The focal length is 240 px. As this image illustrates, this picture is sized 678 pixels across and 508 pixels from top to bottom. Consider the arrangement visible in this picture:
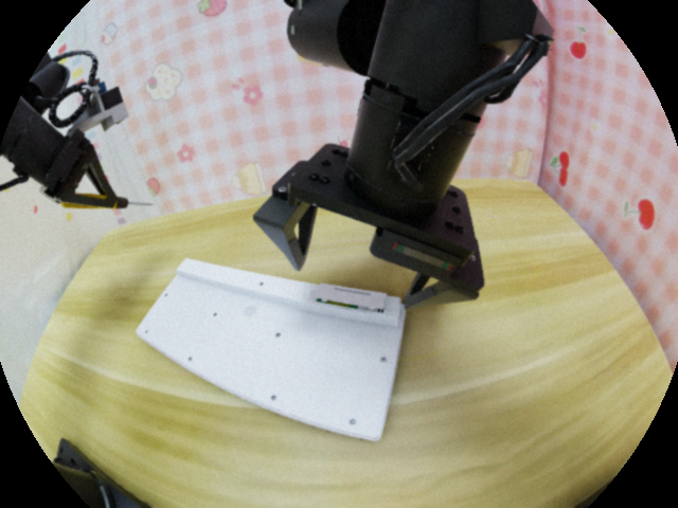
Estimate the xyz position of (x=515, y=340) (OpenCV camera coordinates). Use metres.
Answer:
(0.166, 0.081, 0.178)

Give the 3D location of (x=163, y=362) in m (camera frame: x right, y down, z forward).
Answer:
(-0.184, 0.114, 0.194)

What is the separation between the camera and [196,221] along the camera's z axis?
39.1 centimetres

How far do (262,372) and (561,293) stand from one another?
33.0cm

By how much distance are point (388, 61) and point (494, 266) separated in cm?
25.6

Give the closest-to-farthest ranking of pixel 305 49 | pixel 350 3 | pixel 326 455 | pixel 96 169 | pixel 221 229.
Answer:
pixel 350 3 → pixel 305 49 → pixel 326 455 → pixel 96 169 → pixel 221 229

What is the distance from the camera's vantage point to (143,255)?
0.337 metres

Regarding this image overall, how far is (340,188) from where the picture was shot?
0.395 feet

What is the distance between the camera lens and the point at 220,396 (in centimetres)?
17.1

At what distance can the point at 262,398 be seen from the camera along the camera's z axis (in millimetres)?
161

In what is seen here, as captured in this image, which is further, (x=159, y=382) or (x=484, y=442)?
(x=159, y=382)

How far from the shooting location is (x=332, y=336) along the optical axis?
7.85 inches

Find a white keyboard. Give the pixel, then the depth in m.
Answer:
[295, 375], 0.175 m

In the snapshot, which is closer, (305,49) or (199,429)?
(305,49)

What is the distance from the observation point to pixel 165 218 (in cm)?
42.4

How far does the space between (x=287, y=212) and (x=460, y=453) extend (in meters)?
0.208

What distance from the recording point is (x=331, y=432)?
0.148 meters

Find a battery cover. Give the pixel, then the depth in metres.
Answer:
[335, 291], 0.215 metres

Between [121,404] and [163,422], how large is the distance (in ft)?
0.233
